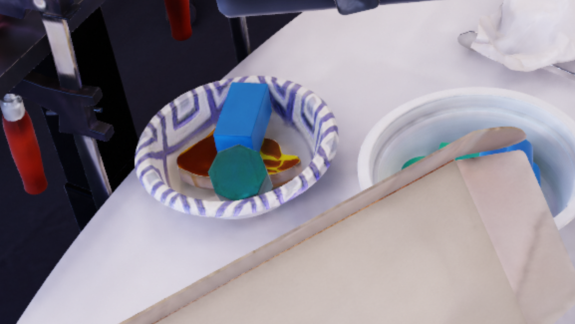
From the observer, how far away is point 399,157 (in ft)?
2.742

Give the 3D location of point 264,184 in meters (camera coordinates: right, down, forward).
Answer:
(-0.016, 0.016, 0.824)

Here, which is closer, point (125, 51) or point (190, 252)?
point (190, 252)

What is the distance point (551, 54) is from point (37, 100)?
396 mm

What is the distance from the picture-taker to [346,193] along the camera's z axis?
2.833ft

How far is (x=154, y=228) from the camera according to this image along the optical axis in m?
0.859

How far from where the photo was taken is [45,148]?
2.078 m

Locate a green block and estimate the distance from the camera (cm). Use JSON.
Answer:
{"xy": [228, 182], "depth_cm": 81.8}

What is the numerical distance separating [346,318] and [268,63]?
1.225ft

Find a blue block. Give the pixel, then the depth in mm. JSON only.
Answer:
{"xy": [253, 115], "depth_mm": 865}

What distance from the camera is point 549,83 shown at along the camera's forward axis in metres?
0.927

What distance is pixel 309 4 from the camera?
606 millimetres

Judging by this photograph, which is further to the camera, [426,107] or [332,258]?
[426,107]

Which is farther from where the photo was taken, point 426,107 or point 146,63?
point 146,63

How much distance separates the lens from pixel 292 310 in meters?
0.643

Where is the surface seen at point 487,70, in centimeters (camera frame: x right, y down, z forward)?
(16.0, -7.3, 94.6)

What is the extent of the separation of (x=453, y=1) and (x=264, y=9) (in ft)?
1.445

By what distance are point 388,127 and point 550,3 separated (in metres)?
0.205

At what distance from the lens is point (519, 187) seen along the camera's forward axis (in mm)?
683
